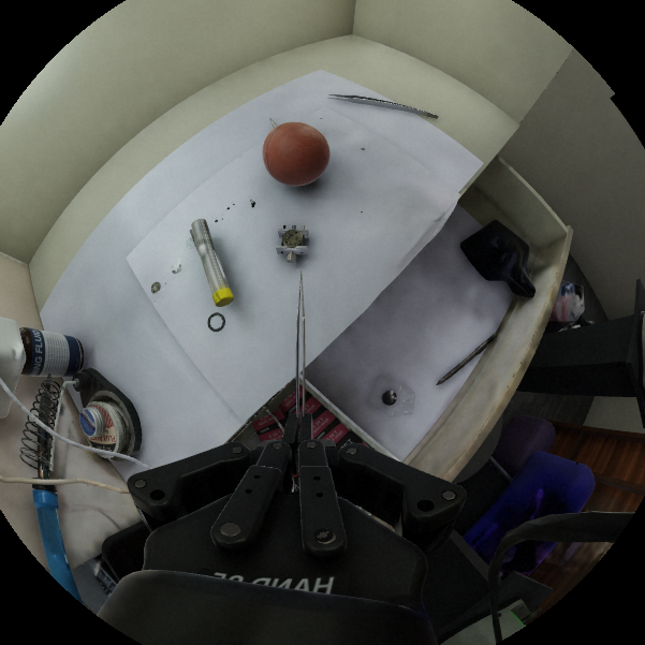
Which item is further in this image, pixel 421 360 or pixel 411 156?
pixel 421 360

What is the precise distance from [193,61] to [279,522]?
0.509 m

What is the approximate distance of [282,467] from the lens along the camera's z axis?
9.1 cm

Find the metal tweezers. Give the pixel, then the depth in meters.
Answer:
(345,98), 0.246 meters

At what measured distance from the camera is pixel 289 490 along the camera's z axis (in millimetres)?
102

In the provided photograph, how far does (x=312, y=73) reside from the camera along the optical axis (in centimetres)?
26.8

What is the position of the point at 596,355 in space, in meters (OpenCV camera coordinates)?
(0.615, 0.079, 0.335)

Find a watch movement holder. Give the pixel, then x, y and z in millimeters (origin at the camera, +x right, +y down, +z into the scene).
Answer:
[291, 249], at (-25, -59, 201)

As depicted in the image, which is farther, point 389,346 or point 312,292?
point 389,346

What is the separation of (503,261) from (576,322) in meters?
1.233

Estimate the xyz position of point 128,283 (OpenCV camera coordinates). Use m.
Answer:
(-0.198, -0.039, 0.207)

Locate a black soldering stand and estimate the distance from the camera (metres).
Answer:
(88, 380), 0.176 metres

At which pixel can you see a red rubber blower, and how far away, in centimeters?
(290, 143), 16.8 centimeters

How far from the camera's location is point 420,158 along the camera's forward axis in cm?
24.0

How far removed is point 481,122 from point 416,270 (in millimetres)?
287

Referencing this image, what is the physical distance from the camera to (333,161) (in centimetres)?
23.1

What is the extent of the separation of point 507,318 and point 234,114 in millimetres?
560

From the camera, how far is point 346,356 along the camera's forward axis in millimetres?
380

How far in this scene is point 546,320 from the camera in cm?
29.8

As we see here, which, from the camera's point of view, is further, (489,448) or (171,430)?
(489,448)

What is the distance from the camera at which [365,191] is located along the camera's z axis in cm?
22.5
